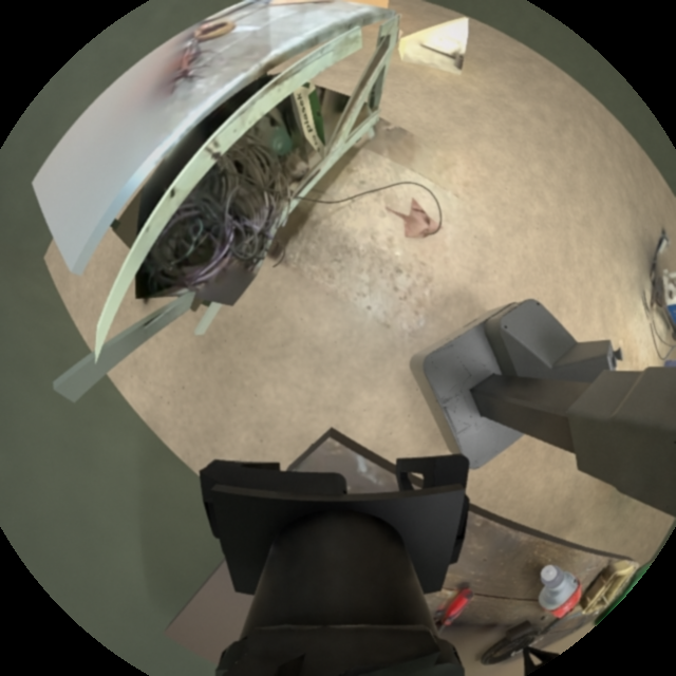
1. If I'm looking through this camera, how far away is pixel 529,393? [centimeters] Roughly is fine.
It's about 56 cm away.
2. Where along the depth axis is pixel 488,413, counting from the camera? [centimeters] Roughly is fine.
Depth: 77 cm.
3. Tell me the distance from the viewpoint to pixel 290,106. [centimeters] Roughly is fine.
Roughly 84 cm.
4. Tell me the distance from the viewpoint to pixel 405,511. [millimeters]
Around 86 mm.
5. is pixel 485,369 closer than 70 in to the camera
Yes
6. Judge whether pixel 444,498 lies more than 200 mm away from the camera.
No
